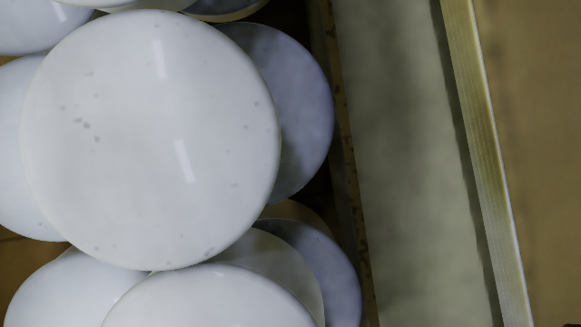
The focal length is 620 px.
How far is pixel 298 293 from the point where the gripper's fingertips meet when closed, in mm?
148

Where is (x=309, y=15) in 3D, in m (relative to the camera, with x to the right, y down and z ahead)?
(0.011, -0.086, 0.364)

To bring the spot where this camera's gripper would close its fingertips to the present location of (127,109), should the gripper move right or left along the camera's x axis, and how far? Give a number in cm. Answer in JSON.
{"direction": "left", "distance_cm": 4.8}

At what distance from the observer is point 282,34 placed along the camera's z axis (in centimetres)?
30.2

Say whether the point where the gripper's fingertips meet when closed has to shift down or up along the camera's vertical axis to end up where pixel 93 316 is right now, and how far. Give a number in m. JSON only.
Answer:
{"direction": "down", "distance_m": 0.045}

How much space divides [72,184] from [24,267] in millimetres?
209

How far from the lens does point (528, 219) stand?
32.6 cm

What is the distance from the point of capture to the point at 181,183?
21.4cm

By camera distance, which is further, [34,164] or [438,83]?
[438,83]

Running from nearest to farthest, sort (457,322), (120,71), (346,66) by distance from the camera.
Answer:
(120,71)
(346,66)
(457,322)

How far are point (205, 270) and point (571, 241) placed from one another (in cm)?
20.6

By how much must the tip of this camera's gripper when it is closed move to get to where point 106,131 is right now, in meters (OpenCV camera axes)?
(-0.055, -0.041, 0.114)

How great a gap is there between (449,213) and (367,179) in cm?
5.9

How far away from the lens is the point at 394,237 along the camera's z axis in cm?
40.8

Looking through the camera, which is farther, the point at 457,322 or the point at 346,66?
the point at 457,322

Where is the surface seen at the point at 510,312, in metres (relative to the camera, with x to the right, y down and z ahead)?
(0.127, 0.086, 0.361)

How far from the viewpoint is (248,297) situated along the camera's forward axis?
225mm

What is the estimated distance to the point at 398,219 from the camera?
1.334 ft

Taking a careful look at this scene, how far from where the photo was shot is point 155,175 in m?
0.21

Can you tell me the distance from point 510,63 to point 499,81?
0.01 meters

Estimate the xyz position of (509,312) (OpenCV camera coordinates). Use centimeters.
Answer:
(12.7, 8.7, 36.2)

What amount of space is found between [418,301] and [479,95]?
157 mm

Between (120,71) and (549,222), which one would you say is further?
(549,222)

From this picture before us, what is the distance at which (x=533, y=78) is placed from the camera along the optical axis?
0.32 meters

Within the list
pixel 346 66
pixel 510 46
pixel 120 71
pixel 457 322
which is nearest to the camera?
pixel 120 71

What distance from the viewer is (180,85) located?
0.21 meters

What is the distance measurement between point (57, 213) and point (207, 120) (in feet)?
0.21
